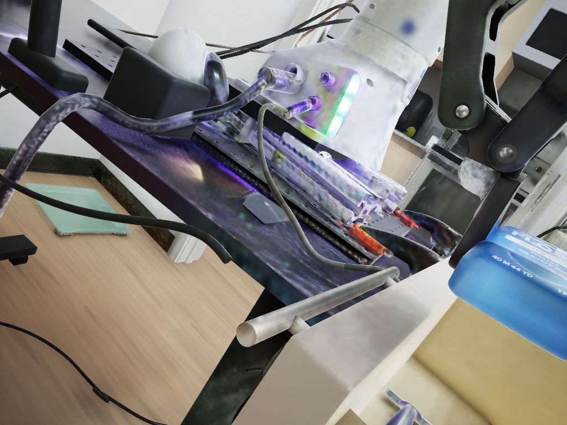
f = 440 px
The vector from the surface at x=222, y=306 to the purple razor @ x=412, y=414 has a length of 138.3 cm.
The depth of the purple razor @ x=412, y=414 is 27.5 cm.
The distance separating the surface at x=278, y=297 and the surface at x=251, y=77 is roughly 133.5 cm.
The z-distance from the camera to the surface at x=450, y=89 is 14.2 cm.
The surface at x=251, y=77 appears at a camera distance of 152.6 cm.
